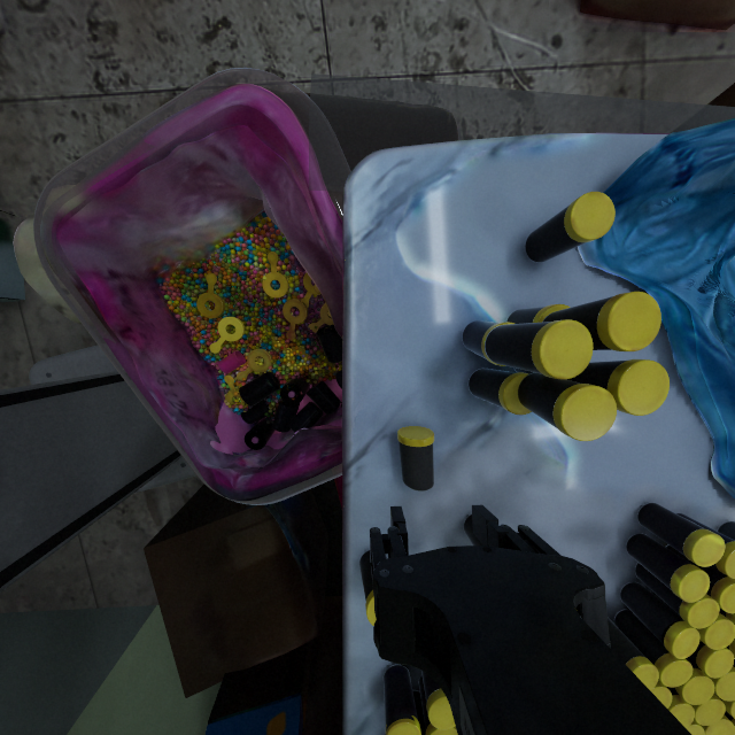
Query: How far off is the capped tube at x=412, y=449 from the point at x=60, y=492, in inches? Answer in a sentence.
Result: The point at x=60, y=492 and the capped tube at x=412, y=449 are 19.8 in apart.
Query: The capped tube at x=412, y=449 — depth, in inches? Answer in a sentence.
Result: The capped tube at x=412, y=449 lies at roughly 8.5 in from the camera.
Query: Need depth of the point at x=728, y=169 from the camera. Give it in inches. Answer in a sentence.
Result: Along the camera's viewing axis, the point at x=728, y=169 is 7.5 in out.
